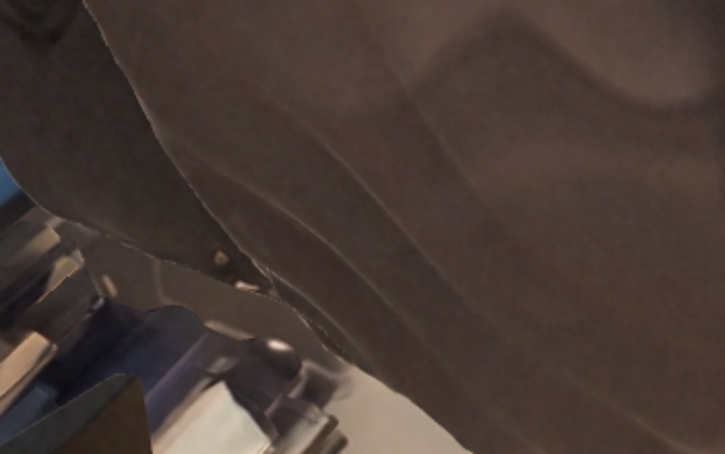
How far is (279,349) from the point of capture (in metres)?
1.777

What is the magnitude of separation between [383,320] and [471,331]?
0.178 feet

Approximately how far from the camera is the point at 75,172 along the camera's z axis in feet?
2.528

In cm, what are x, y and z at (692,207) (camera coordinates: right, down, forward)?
(9.0, -0.5, 26.9)

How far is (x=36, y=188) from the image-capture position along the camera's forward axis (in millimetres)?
832

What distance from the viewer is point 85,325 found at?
1709 mm

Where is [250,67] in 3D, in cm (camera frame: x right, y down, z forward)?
(-3.8, -5.6, 35.5)

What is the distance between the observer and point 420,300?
394mm

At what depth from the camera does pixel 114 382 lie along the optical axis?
11.2 centimetres

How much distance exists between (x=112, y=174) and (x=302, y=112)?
42.1 centimetres

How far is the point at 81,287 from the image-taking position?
1697 millimetres

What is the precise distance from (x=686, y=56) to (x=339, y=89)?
126 mm

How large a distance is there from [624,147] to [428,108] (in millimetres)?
66

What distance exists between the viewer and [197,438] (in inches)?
64.46

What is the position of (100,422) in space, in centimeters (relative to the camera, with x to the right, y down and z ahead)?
(-2.6, 1.9, 10.4)

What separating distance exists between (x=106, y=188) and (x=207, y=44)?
42.2cm

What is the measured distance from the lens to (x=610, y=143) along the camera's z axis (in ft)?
0.896
